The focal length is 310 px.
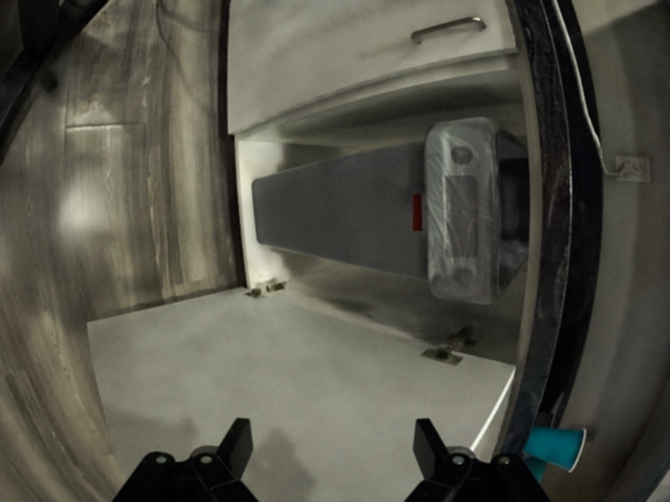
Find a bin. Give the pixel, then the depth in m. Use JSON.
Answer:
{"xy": [359, 204], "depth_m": 0.558}

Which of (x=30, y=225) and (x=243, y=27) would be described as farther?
(x=243, y=27)

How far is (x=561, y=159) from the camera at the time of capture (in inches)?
11.03

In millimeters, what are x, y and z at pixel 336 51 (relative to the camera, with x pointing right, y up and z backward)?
(2, 358, -478)

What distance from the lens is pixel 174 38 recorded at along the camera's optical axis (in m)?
0.682

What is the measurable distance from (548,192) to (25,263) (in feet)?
3.315

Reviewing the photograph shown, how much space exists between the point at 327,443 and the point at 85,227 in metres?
0.739

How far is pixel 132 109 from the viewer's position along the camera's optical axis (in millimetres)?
643

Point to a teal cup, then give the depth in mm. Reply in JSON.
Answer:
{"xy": [564, 450], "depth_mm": 393}

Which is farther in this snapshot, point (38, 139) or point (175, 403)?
point (38, 139)

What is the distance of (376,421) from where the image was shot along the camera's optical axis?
29.2 cm

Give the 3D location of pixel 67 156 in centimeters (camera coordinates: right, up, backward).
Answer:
(-65.5, 23.2, -53.6)

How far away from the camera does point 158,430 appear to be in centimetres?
25.9

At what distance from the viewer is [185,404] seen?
12.28 inches

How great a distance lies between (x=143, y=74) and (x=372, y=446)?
959 mm

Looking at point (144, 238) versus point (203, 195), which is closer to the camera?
point (144, 238)

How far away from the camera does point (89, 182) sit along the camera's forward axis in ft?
1.938

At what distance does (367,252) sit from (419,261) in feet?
0.358

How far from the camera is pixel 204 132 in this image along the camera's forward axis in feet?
2.668
